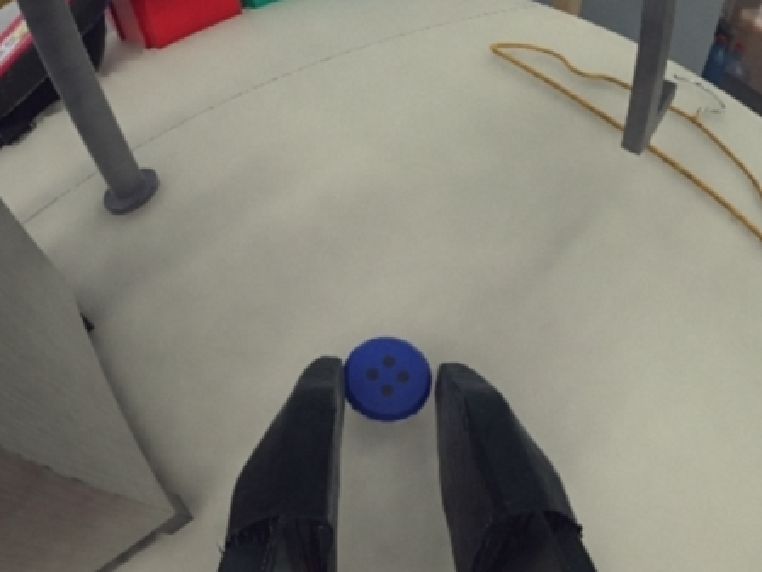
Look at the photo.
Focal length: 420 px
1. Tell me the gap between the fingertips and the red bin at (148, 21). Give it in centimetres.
42.0
